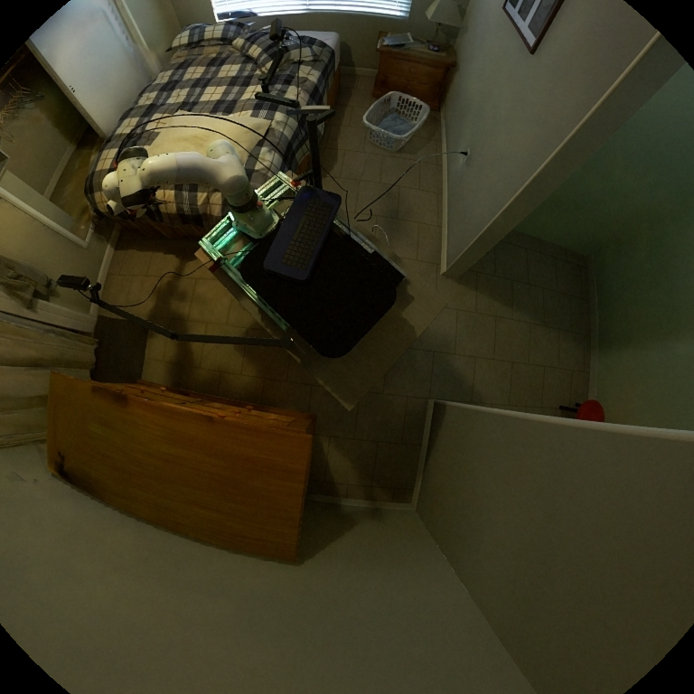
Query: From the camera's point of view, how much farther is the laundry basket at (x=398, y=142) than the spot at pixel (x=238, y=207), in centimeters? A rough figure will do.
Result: 90 centimeters
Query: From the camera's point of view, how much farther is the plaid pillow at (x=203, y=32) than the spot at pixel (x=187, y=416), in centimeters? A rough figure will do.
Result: 28 centimeters
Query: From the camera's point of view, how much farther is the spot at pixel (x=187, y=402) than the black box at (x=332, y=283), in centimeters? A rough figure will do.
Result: 46 centimeters
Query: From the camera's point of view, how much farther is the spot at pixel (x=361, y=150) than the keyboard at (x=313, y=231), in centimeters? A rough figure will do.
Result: 109 centimeters
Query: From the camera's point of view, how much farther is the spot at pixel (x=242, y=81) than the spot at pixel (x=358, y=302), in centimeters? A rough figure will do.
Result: 40 centimeters
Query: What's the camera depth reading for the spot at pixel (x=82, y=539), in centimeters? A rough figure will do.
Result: 67 centimeters
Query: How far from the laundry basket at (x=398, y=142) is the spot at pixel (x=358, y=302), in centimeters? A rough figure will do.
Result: 175 centimeters
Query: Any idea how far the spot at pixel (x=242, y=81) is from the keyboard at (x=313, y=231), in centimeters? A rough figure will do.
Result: 155 centimeters
